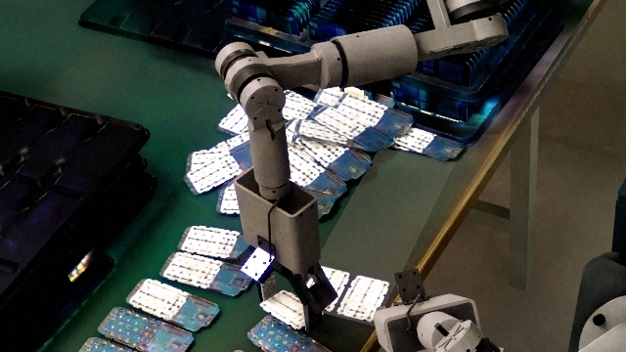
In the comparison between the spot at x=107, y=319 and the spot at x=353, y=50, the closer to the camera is the spot at x=353, y=50.
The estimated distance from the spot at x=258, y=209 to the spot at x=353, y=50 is 0.2 meters.
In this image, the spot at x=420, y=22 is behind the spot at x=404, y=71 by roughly 0.4 meters.
